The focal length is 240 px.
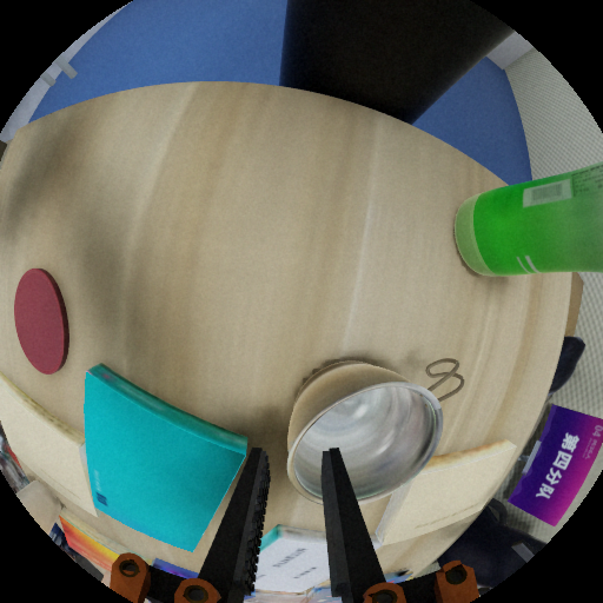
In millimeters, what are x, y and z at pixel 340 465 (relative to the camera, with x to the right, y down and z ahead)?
(16, 66, 79)

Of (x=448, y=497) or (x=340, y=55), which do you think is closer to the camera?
(x=340, y=55)

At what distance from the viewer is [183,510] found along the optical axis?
0.413 ft

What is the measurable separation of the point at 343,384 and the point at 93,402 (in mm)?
168

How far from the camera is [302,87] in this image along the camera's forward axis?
143mm

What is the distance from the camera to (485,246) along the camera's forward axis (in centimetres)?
12.0

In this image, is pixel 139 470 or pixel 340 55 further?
pixel 139 470

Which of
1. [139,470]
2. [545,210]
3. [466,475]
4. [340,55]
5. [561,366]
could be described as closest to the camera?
[545,210]

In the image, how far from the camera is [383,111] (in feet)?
0.460

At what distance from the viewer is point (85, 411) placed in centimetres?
11.0

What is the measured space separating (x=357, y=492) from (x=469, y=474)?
0.549 ft

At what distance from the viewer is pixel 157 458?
120mm

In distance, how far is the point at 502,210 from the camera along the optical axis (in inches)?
3.93

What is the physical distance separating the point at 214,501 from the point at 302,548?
11.7cm

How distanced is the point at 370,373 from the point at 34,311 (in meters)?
0.258

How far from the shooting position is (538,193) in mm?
72

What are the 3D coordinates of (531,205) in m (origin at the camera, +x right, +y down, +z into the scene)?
(0.125, -0.052, 0.078)

